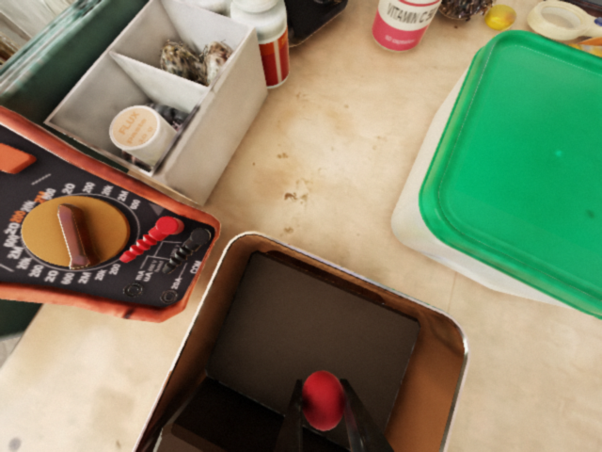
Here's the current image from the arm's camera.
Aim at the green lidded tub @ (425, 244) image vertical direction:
up
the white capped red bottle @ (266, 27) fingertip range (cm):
24.8
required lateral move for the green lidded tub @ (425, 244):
right
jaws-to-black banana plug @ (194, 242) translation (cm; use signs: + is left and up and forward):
[7.4, 4.9, 4.3]
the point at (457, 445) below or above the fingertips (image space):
below
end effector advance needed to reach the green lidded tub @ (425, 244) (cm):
6.6
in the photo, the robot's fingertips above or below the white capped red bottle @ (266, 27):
below
